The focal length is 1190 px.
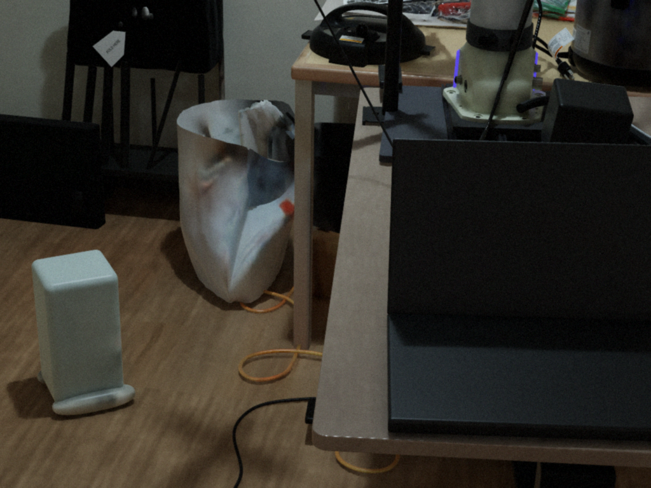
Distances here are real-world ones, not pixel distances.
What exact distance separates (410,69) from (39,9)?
1.506 meters

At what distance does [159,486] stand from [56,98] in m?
1.684

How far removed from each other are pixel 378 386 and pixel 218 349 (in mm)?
1611

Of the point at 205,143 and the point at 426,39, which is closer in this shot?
the point at 426,39

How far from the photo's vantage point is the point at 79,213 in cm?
351.9

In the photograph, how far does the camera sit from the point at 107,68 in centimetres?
340.8

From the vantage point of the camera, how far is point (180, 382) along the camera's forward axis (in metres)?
2.802

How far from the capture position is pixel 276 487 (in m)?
2.454

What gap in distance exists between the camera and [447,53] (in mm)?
2712

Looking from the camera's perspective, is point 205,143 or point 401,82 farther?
point 205,143

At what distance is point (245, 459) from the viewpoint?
2537mm

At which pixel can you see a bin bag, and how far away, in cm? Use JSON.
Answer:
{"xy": [229, 218], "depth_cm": 303.0}

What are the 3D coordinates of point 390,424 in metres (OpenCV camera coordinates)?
(0.069, 0.192, 1.273)

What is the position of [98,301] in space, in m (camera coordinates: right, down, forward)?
(-0.492, 0.125, 2.583)

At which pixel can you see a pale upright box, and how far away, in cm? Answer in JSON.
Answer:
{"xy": [72, 359], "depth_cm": 261.6}

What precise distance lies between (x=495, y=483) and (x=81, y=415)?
3.042 feet

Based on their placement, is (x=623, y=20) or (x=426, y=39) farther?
(x=426, y=39)

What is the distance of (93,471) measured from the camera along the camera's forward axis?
97.98 inches

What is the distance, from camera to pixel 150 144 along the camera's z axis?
12.312ft

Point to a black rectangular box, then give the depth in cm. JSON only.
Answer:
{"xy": [28, 150], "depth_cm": 347.7}
